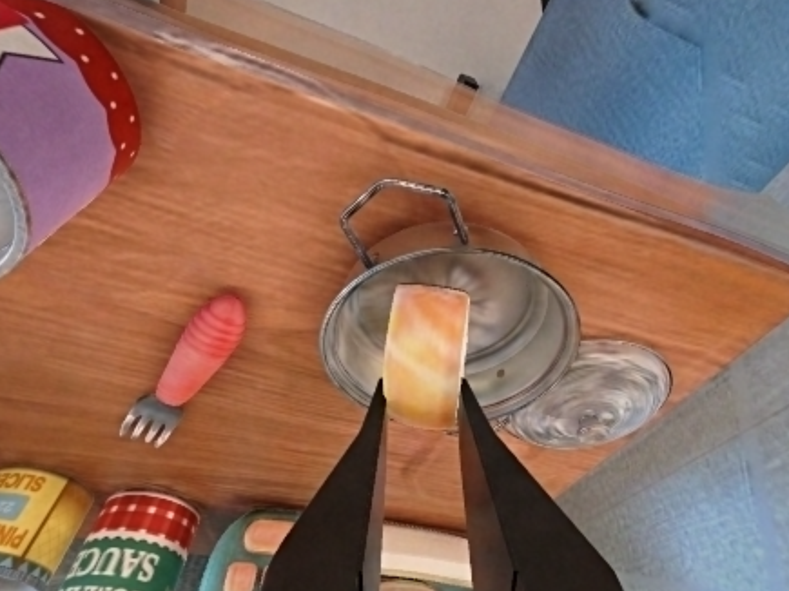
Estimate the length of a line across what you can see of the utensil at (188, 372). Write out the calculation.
True span ~ 1.9 cm
Opposite edges: (170, 359), (203, 384)
Span in pixels = sqrt((203 - 170)**2 + (384 - 359)**2) = 41 px
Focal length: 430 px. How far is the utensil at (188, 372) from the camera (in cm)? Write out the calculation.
Depth = focal length * true span / span in pixels = 430 * 1.9 / 41 = 19.9 cm
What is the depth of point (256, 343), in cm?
20.7
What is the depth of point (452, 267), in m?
0.18
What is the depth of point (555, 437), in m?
0.23
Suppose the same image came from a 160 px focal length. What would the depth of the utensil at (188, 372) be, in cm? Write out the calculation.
Depth = focal length * true span / span in pixels = 160 * 1.9 / 41 = 7.4 cm
